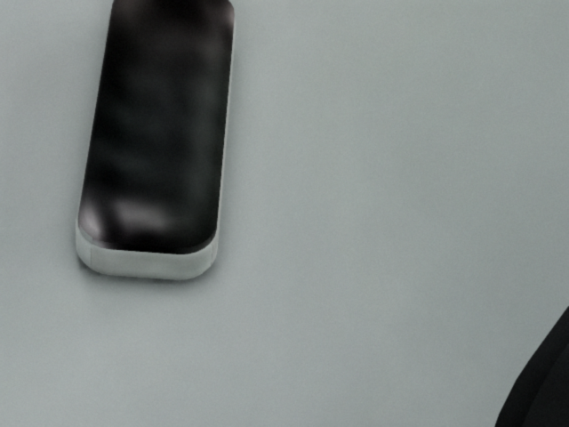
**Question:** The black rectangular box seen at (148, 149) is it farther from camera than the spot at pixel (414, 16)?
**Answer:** No.

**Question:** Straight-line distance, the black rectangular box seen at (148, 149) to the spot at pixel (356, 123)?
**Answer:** 8.9 cm.

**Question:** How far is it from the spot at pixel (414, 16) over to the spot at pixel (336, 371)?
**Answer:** 17.7 cm.

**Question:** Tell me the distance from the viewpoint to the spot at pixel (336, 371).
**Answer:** 48.4 cm.

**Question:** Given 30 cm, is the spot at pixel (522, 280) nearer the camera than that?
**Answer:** No.

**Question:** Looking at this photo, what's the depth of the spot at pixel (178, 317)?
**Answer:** 49.2 cm.

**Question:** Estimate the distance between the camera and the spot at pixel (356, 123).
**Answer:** 55.5 cm.

